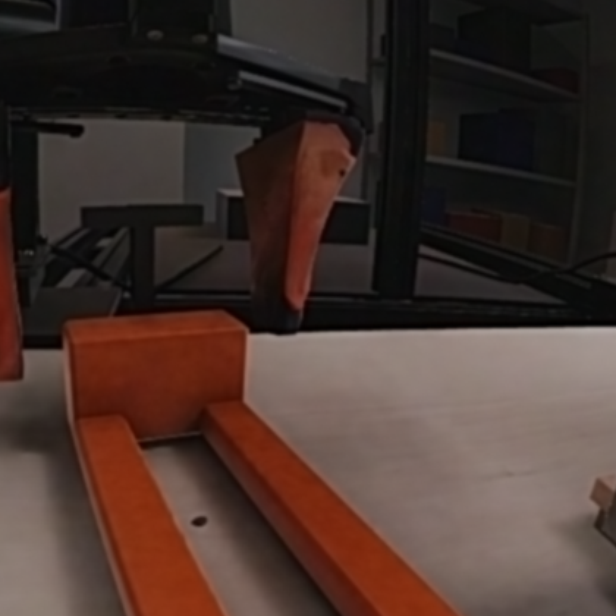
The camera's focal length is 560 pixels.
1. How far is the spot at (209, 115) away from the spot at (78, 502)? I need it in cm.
12.6 cm
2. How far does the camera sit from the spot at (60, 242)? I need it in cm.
62.3 cm
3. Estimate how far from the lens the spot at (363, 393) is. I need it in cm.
22.9 cm
